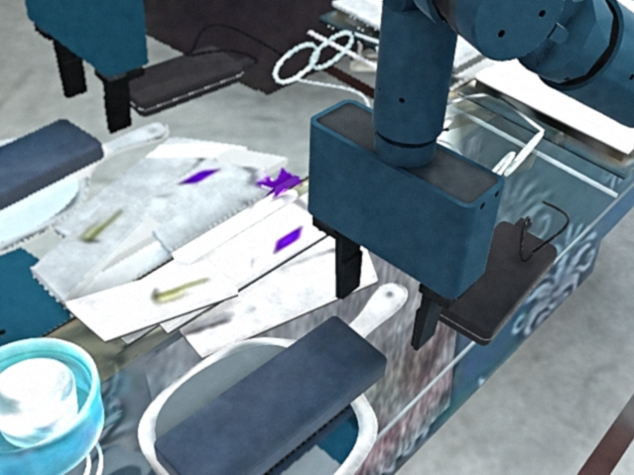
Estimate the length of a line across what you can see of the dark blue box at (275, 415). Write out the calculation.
Real size ≈ 6.6 cm
Edges: (248, 375), (297, 446)
Apparent size = √((297 - 248)² + (446 - 375)²) = 86 px
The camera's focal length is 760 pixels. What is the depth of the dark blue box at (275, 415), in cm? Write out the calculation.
Depth = focal length × real size / apparent size = 760 × 6.6 / 86 = 58.3 cm
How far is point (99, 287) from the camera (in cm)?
62.7
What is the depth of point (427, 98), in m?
0.47
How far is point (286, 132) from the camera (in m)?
0.73
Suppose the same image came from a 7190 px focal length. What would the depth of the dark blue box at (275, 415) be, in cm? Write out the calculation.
Depth = focal length × real size / apparent size = 7190 × 6.6 / 86 = 551.8 cm
